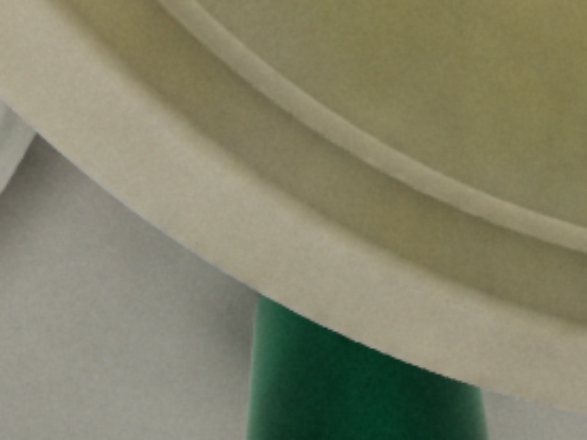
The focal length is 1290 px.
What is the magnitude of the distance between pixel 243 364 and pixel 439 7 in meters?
0.078

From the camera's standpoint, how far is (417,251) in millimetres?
93

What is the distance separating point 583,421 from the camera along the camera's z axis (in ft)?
0.582

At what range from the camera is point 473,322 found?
0.305 feet

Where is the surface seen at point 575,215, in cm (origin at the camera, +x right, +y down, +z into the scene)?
(2.2, 0.0, 10.0)

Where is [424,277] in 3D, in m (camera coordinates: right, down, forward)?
(0.009, 0.004, 0.092)

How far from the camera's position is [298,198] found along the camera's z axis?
8.9 centimetres

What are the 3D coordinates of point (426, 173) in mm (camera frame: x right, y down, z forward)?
(10, -3, 97)

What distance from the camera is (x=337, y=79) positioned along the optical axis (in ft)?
0.317

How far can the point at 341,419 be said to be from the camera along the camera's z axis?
0.131 m

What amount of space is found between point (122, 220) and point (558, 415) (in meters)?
0.066

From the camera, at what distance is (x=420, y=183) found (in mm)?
97

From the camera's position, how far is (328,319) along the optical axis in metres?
0.093

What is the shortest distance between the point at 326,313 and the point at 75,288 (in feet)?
0.263

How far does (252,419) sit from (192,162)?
0.207ft

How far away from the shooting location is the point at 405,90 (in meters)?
0.100
